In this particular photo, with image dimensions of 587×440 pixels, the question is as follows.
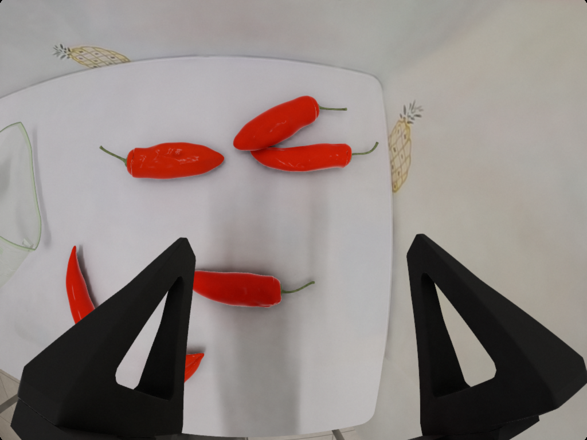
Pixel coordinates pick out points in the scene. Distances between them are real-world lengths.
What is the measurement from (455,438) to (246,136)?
1.027 feet

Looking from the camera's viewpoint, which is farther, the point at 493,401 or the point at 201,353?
the point at 201,353

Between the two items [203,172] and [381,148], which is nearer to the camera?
[203,172]

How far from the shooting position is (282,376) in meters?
0.31

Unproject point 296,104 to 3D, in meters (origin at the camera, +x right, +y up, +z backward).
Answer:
(0.004, 0.149, -0.302)

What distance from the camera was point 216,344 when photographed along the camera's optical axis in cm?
29.5

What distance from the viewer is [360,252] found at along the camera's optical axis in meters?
0.34

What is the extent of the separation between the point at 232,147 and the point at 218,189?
60mm

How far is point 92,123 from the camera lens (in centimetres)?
28.5

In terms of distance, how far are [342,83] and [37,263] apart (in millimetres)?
580

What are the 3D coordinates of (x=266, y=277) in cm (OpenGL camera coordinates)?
(-3.2, -6.7, -28.8)

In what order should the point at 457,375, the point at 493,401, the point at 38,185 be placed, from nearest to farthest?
the point at 493,401 → the point at 457,375 → the point at 38,185

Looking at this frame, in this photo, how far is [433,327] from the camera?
0.08 m

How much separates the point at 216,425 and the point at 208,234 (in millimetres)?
297

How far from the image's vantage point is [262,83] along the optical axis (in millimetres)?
336

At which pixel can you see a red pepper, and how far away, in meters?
[182,155], 0.273 meters

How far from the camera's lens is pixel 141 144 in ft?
0.98

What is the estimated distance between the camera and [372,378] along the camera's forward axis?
0.33m
